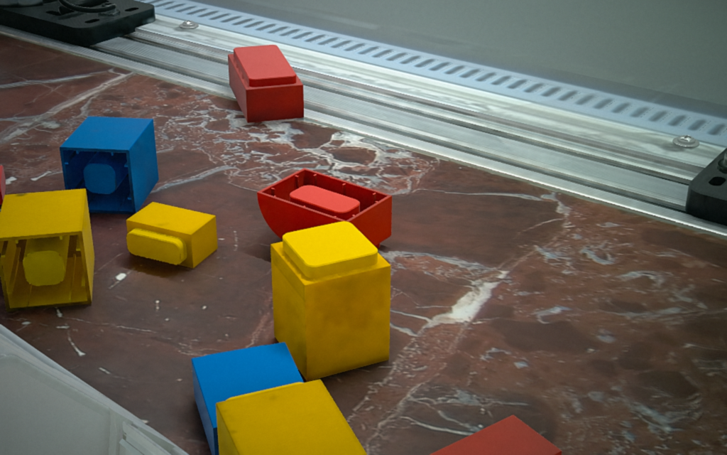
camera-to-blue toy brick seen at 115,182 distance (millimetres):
469
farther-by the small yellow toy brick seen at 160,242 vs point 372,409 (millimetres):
78
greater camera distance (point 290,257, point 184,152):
point 184,152
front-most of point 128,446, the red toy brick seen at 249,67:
point 128,446
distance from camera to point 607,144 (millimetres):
540
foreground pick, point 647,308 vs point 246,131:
point 647,308
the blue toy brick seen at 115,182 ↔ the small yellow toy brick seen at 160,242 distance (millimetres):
59
